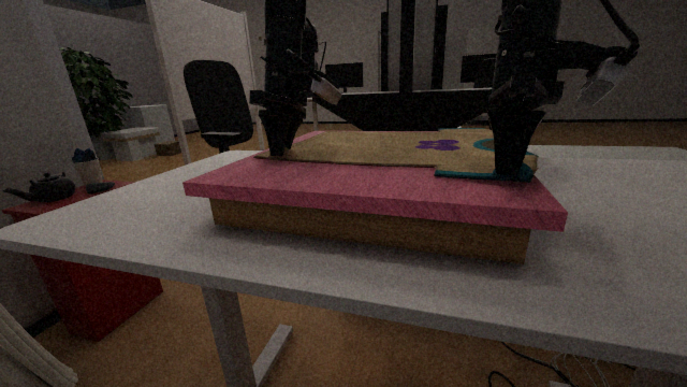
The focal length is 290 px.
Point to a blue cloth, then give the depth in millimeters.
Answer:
(77, 157), 1176 millimeters

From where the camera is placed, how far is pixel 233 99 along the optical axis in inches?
81.50

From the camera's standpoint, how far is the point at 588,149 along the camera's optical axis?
124.5 centimetres

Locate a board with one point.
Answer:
[363,192]

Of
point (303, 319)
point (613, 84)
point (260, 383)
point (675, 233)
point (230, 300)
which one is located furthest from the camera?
point (303, 319)

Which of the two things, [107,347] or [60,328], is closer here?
[107,347]

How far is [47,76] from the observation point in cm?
121.8

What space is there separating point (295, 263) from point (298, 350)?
93.1 centimetres

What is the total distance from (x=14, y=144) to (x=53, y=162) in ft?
0.448

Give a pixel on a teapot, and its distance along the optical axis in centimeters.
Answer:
(50, 191), 105.1 centimeters

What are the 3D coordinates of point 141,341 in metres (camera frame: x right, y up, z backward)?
(-0.816, -0.595, -1.176)

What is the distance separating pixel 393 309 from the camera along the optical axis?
0.265 m

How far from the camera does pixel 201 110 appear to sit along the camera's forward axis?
183.5 centimetres

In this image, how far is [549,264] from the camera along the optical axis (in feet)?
1.020

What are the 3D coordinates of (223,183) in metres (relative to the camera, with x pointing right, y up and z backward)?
(-0.160, 0.014, -0.389)

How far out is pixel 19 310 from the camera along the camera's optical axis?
117.9 cm

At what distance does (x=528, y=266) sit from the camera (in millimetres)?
311

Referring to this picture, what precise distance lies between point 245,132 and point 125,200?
5.564 feet

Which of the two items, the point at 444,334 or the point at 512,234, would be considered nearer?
the point at 512,234

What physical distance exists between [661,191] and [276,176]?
0.625 m
